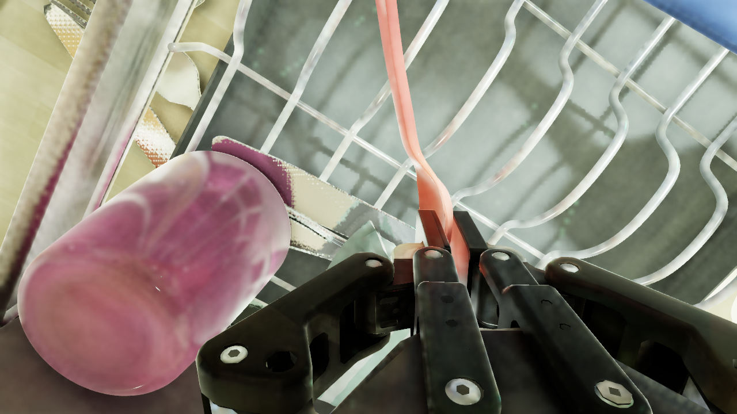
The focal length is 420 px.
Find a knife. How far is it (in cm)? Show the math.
Position in the image: (318, 238)
Opposite edges: (300, 251), (316, 223)
Size in pixels = sqrt((316 - 300)^2 + (251 - 223)^2) = 32 px
Physical size: about 1.7 cm
Distance from the camera = focal length * physical size / size in pixels = 420 * 1.7 / 32 = 22.3 cm
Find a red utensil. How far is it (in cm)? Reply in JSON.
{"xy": [391, 45], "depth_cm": 13.8}
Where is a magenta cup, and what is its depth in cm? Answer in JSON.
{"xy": [96, 282], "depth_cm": 12.4}
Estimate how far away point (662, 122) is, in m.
0.200
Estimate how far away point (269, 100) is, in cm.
22.8
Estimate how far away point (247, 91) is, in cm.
22.6
